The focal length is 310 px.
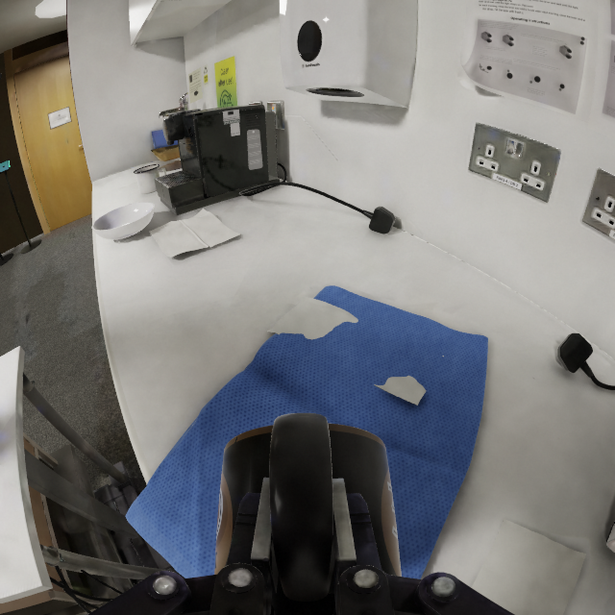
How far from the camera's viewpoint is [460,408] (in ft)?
0.914

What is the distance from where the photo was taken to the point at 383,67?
382mm

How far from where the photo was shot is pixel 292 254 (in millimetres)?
529

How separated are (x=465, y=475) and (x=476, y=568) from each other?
3.45 inches

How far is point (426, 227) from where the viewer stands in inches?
21.87

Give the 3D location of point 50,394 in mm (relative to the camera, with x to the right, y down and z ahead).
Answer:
(-1436, 486, 1252)

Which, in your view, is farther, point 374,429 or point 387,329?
point 387,329

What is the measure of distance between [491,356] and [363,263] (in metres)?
0.255

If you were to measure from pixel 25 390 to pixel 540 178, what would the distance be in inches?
44.06

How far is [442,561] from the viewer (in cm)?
16.9

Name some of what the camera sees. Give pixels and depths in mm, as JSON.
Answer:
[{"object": "black coffee machine", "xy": [216, 158], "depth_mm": 674}, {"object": "black power plug", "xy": [575, 356], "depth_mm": 289}, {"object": "napkin", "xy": [172, 244], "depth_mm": 570}]

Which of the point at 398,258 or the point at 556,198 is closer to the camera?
the point at 556,198

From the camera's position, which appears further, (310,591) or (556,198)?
(556,198)

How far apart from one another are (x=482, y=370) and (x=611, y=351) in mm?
272

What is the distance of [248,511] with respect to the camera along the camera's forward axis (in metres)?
0.081

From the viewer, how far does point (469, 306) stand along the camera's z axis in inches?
16.37

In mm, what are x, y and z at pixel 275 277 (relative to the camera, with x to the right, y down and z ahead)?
(-50, -47, 474)

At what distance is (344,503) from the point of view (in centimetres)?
8.2
